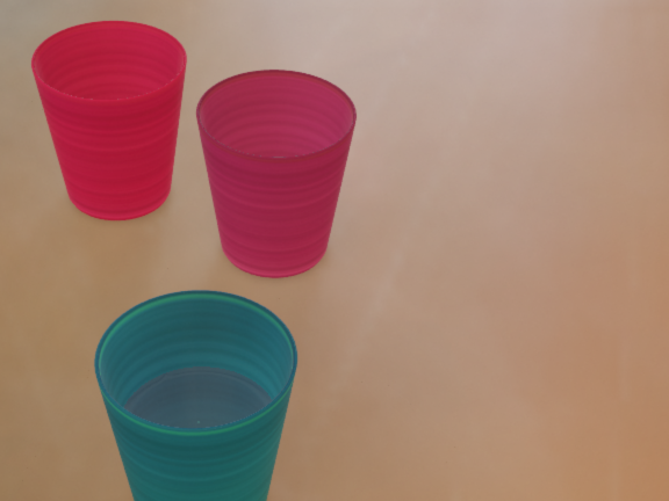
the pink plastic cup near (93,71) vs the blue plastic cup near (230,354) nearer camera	The blue plastic cup.
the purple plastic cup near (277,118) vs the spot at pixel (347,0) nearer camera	The purple plastic cup near (277,118).
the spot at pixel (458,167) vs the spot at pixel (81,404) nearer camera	The spot at pixel (81,404).
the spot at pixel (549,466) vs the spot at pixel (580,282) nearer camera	The spot at pixel (549,466).
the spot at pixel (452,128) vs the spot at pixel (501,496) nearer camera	The spot at pixel (501,496).
